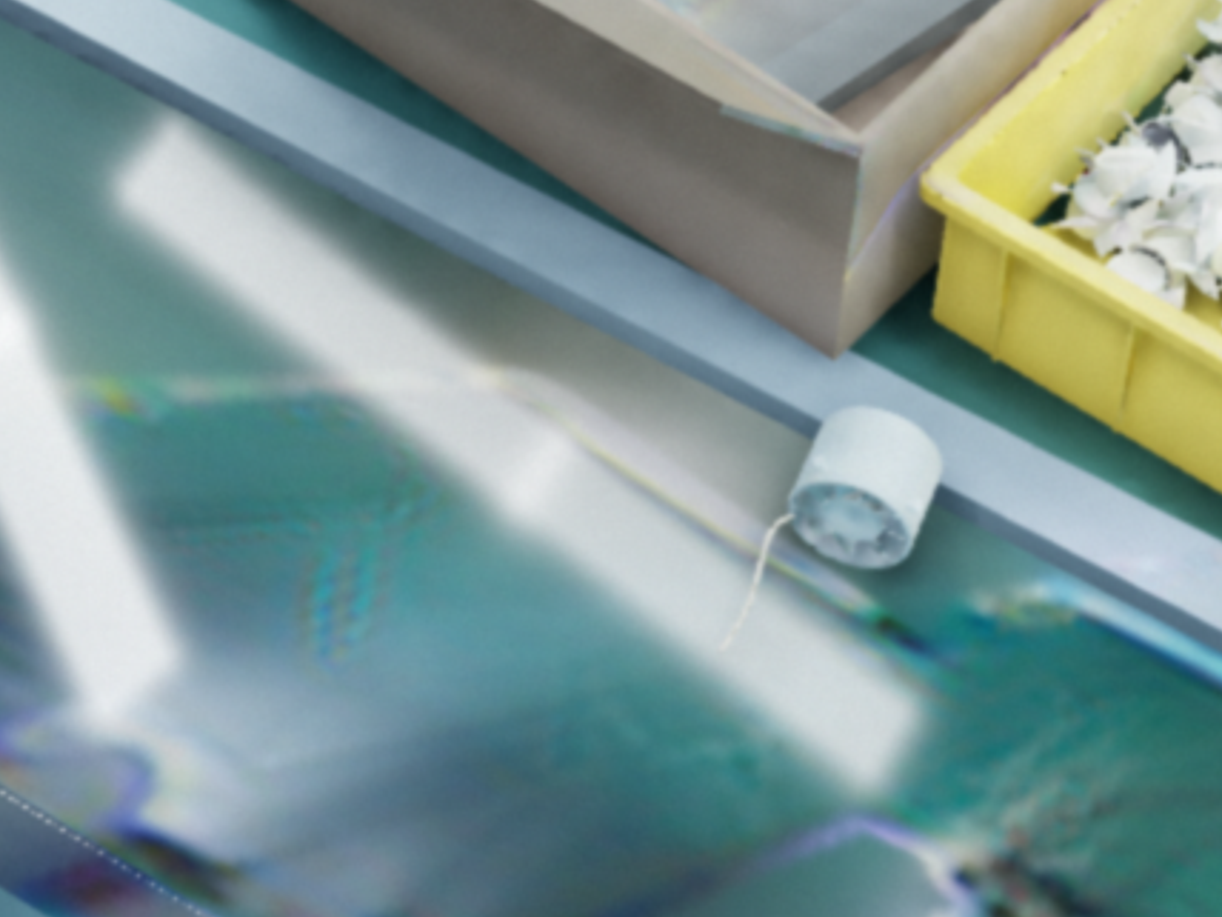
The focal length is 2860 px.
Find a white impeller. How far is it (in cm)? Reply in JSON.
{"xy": [1149, 178], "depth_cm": 121.0}
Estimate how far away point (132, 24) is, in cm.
125.8
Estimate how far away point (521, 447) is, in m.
1.143
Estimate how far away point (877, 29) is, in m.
1.249
